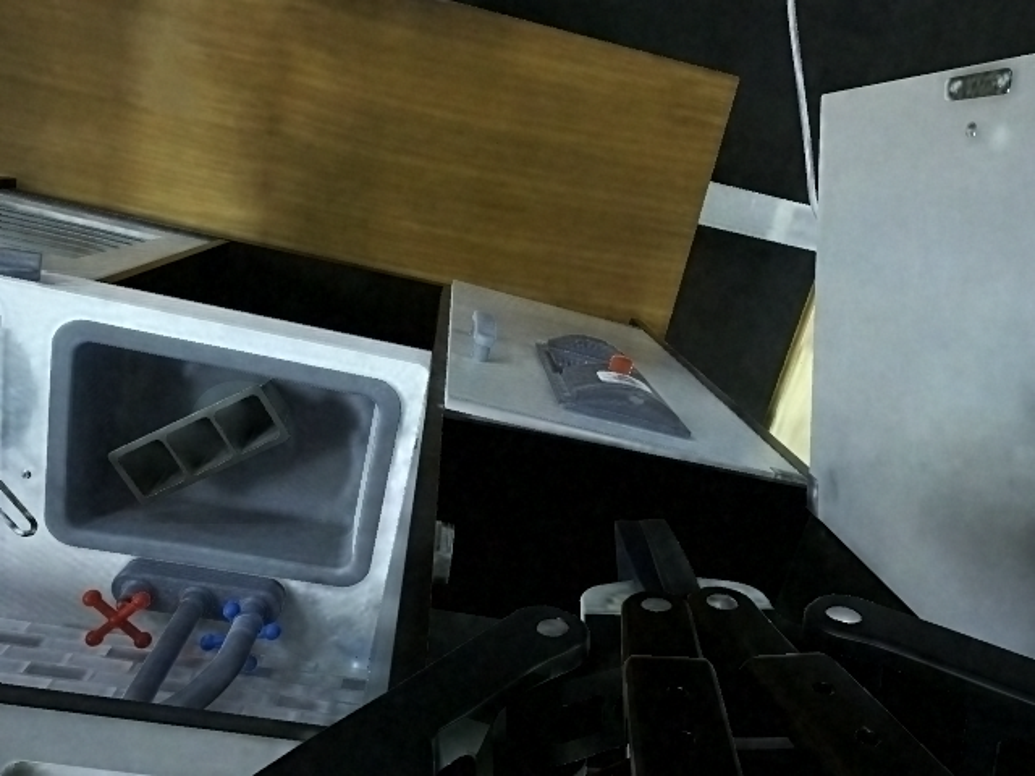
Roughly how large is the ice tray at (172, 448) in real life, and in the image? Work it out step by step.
True span ≈ 13.7 cm
Opposite edges: (124, 480), (286, 405)
Apparent span = √((286 − 124)² + (480 − 405)²) = 179 px
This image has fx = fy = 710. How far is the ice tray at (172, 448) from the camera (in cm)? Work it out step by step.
Depth = focal length × true span ÷ apparent span = 710 × 13.7 ÷ 179 = 54.3 cm
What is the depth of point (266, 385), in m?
0.582
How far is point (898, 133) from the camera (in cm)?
35.3
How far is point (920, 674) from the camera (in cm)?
10.4
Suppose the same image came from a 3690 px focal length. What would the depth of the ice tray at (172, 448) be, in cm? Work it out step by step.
Depth = focal length × true span ÷ apparent span = 3690 × 13.7 ÷ 179 = 282.4 cm
